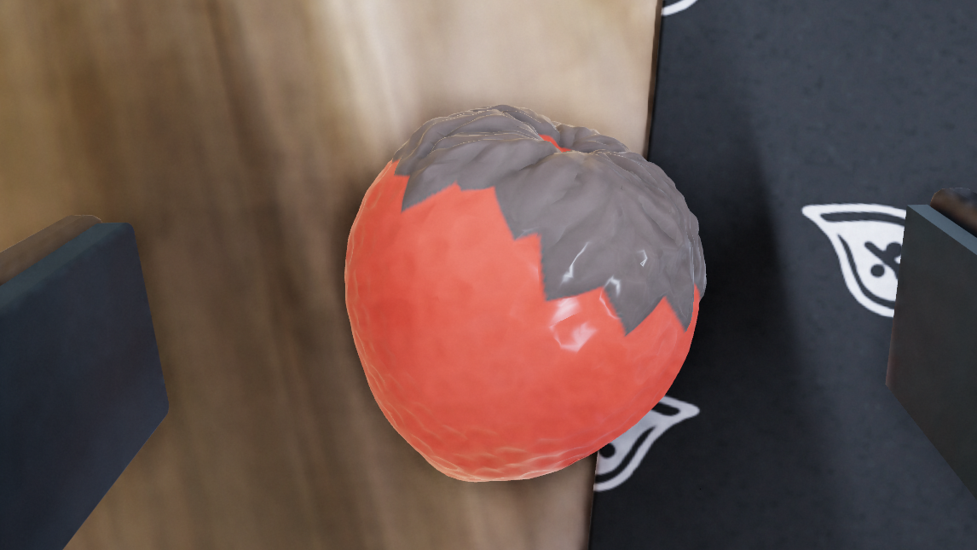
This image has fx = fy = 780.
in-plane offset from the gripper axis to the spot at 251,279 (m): left 0.040 and down 0.011
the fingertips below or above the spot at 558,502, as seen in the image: above
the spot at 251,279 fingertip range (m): 0.052
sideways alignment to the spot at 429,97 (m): left 0.014
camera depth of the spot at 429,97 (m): 0.113
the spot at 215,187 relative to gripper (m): left 0.045, up 0.002 and forward 0.036
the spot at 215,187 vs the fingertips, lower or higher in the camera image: higher
